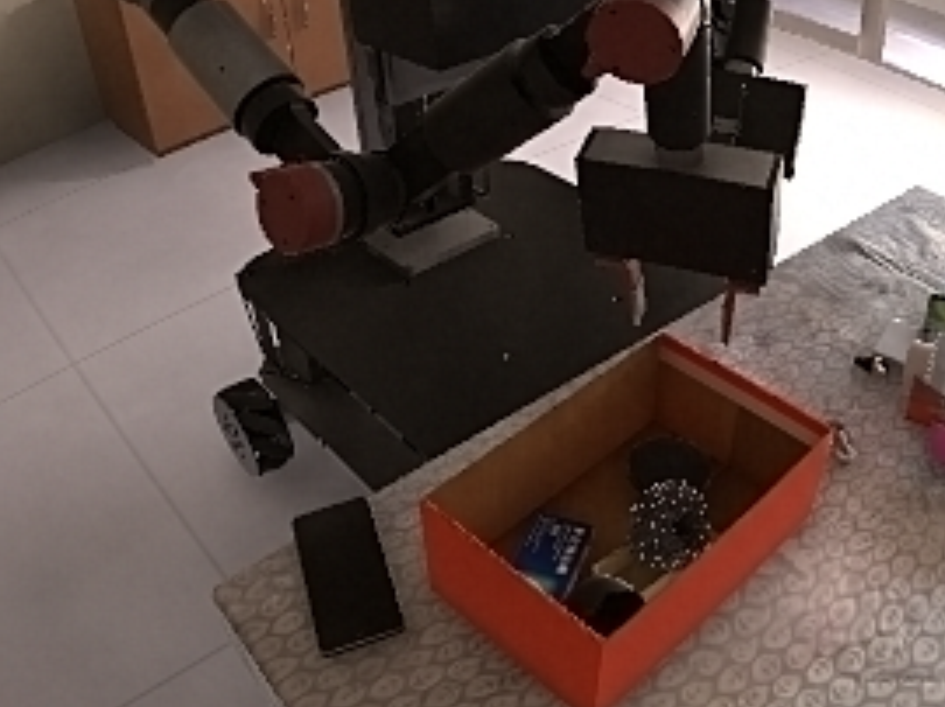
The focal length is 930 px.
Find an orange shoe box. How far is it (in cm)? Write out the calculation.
Position in the image: (596, 446)
Edges: (542, 416), (720, 602)
Size in pixels = sqrt((720 - 542)**2 + (602 - 416)**2) = 257 px
True size ~ 20.8 cm
Depth = focal length * true size / size in pixels = 930 * 20.8 / 257 = 75.3 cm
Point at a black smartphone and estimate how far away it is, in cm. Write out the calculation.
Position in the image: (355, 589)
Edges: (304, 589), (387, 564)
Size in pixels = sqrt((387 - 304)**2 + (589 - 564)**2) = 87 px
True size ~ 7.3 cm
Depth = focal length * true size / size in pixels = 930 * 7.3 / 87 = 78.0 cm
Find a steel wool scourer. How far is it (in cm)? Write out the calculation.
Position in the image: (673, 512)
Edges: (668, 480), (668, 570)
Size in pixels = 570 - 480 = 90 px
True size ~ 7.2 cm
Depth = focal length * true size / size in pixels = 930 * 7.2 / 90 = 74.4 cm
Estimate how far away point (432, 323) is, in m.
1.192
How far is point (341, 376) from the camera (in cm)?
113.5
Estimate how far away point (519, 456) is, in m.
0.754
